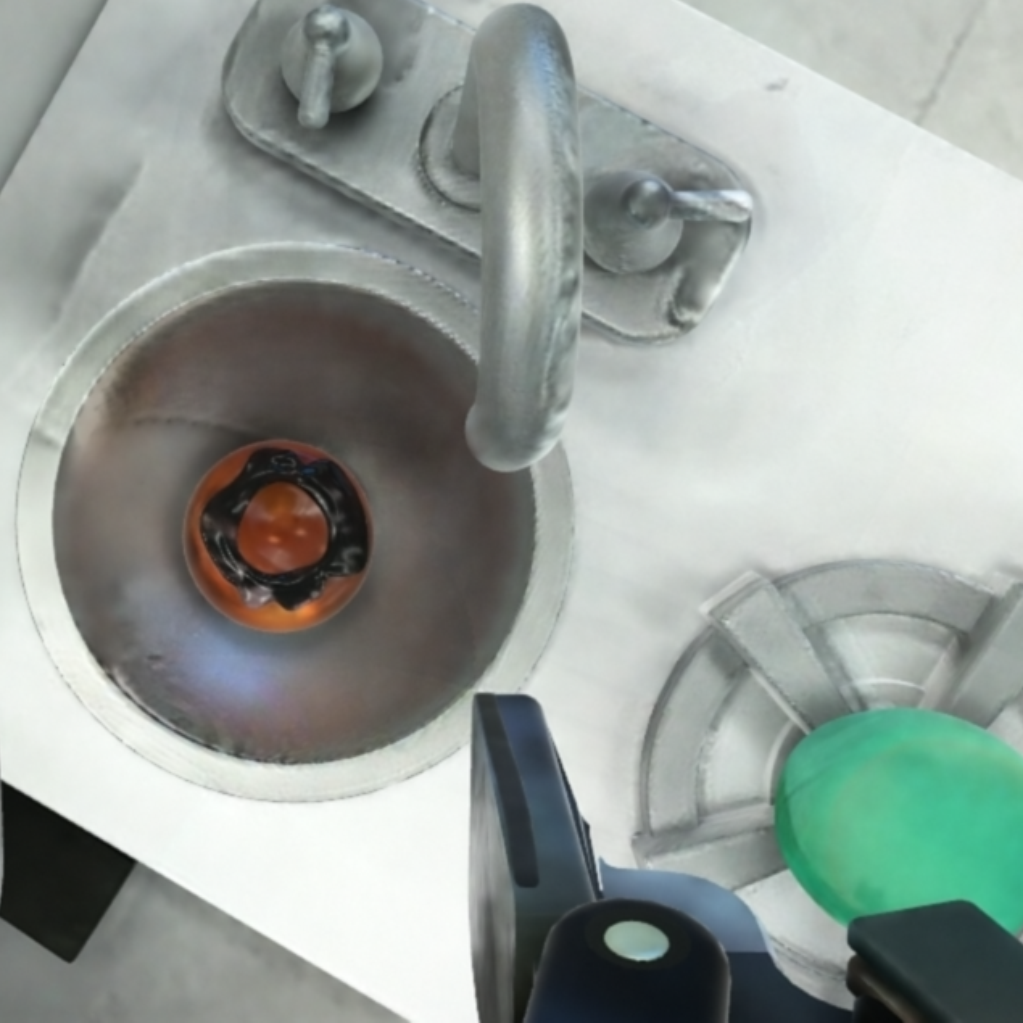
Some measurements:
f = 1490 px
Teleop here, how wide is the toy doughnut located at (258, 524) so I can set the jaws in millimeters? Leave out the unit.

60

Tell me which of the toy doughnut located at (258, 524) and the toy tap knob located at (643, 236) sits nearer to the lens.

toy tap knob

